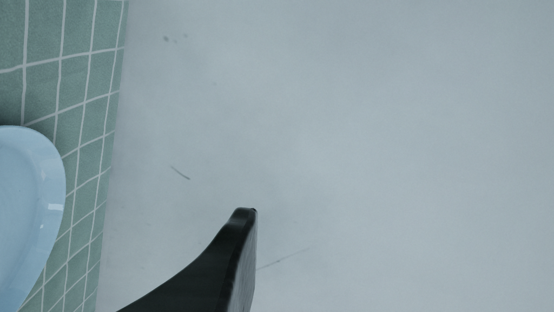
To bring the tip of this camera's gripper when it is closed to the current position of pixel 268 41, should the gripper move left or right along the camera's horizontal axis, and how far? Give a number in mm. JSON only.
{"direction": "left", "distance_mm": 52}

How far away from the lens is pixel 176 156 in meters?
0.45

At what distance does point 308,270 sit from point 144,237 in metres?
0.21

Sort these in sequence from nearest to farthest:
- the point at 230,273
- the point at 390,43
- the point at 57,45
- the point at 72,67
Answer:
1. the point at 230,273
2. the point at 57,45
3. the point at 72,67
4. the point at 390,43

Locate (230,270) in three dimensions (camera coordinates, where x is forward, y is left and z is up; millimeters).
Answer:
(80, 9, -23)

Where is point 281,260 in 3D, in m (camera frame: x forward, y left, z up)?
(0.478, -0.006, -0.125)

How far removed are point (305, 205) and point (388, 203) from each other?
0.293 ft

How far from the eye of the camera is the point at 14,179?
11.73 inches

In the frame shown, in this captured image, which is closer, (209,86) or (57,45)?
(57,45)

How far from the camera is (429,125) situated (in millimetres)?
388

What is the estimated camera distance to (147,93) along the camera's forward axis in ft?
1.39

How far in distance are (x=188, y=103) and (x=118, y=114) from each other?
0.270 ft

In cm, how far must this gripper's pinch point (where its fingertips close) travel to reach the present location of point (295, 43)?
29.0

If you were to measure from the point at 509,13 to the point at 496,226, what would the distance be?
21.3 cm

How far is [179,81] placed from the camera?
0.41m

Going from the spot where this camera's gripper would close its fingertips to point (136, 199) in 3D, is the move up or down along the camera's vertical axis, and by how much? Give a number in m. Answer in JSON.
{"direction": "down", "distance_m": 0.026}

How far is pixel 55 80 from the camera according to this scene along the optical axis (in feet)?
1.03

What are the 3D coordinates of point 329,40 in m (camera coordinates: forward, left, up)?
(0.372, -0.049, 0.108)

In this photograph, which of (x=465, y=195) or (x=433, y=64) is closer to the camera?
(x=433, y=64)

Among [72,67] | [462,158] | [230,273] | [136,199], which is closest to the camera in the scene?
[230,273]

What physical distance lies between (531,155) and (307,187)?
0.22m

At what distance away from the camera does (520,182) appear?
0.40m

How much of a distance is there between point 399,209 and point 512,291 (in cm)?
16.2

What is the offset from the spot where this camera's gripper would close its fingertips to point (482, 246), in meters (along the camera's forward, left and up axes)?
(0.307, -0.178, -0.071)

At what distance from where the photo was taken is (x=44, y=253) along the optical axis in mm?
347

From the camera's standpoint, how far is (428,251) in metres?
0.44

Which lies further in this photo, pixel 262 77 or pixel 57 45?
pixel 262 77
